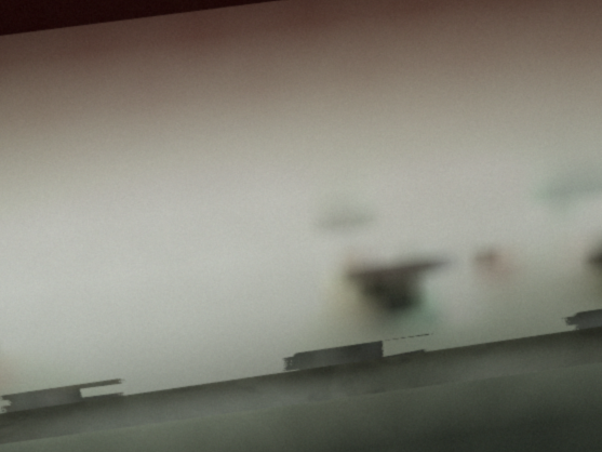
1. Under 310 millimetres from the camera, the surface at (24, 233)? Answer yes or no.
No.
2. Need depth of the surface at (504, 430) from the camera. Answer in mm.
About 759 millimetres.
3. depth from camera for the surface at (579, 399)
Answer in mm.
About 758 millimetres.
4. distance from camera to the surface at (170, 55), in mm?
About 682 millimetres.
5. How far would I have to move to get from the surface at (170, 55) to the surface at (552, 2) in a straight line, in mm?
About 152 millimetres.
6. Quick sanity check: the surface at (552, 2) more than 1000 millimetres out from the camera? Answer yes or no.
No.
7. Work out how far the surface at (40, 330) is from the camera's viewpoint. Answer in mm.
About 715 millimetres.
